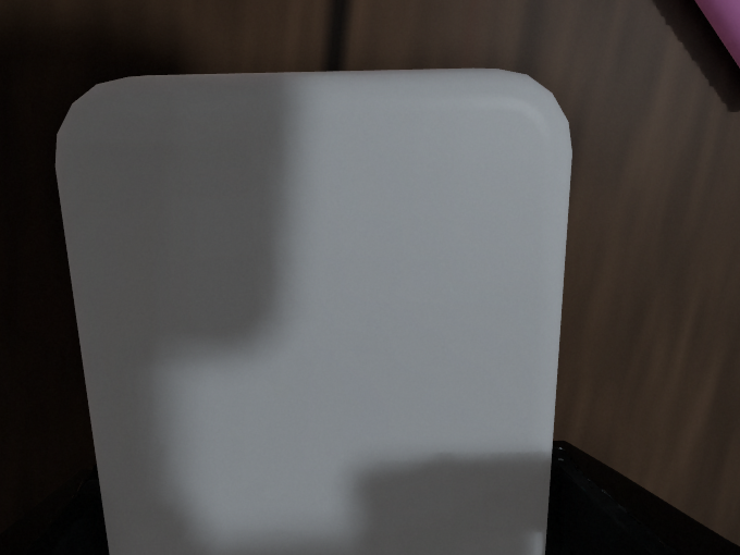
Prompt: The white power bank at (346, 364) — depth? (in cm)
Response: 7.9 centimetres

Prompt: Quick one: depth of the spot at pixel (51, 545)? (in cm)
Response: 6.9 centimetres

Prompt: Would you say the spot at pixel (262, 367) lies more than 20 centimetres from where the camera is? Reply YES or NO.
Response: NO

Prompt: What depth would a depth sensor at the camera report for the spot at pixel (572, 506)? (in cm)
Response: 8.3 centimetres

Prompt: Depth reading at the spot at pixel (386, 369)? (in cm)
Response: 8.0 centimetres

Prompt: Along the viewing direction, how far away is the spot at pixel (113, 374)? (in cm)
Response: 7.6 centimetres

